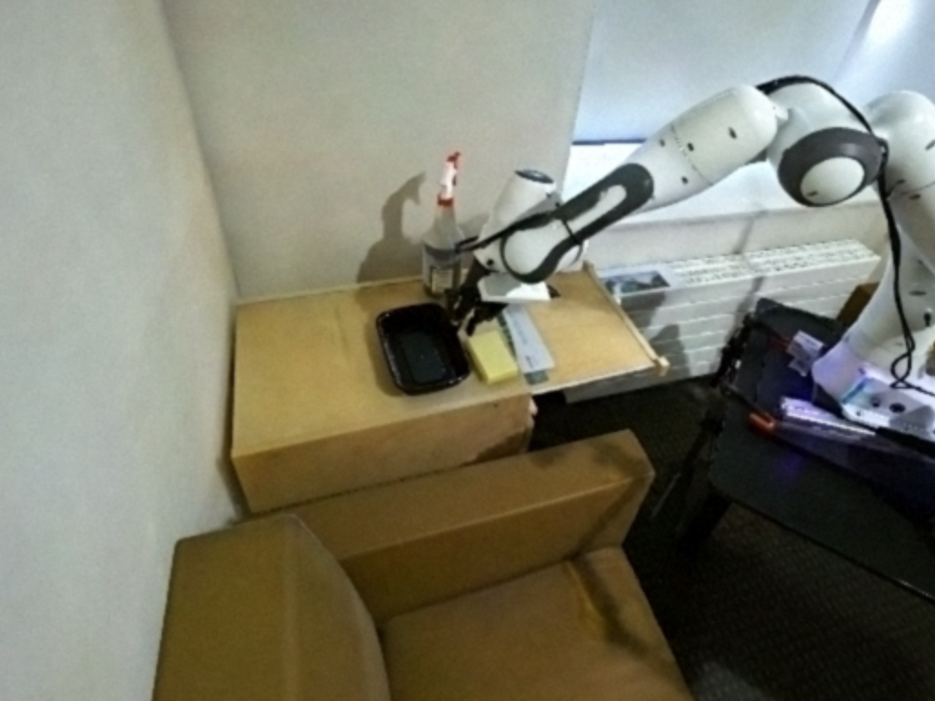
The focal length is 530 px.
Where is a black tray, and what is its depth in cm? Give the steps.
Location: (407, 345)
Edge pixels: (385, 360), (458, 335)
Span in the image = √((458 - 385)² + (360 - 335)²) = 77 px
True span ≈ 15.2 cm
Distance from the camera = focal length × true span / span in the image = 530 × 15.2 / 77 = 104.6 cm
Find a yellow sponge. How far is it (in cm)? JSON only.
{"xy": [498, 360], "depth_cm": 104.9}
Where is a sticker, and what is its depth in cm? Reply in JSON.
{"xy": [647, 282], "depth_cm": 154.2}
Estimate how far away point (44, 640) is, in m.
0.368
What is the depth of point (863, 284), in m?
1.841
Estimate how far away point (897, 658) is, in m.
1.405
